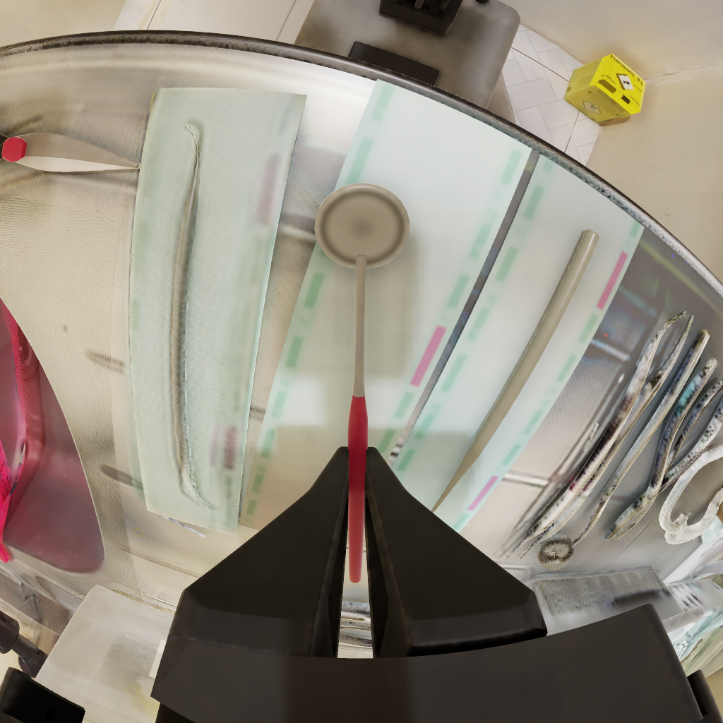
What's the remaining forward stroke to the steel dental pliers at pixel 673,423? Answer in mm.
14 mm

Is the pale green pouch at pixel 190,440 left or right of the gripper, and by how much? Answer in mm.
Left 67 mm

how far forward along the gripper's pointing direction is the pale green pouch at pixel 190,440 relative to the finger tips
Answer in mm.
18 mm

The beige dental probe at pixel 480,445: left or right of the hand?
Right

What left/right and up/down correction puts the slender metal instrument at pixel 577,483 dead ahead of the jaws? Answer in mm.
Right 102 mm, down 35 mm

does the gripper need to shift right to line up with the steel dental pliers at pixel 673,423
Yes

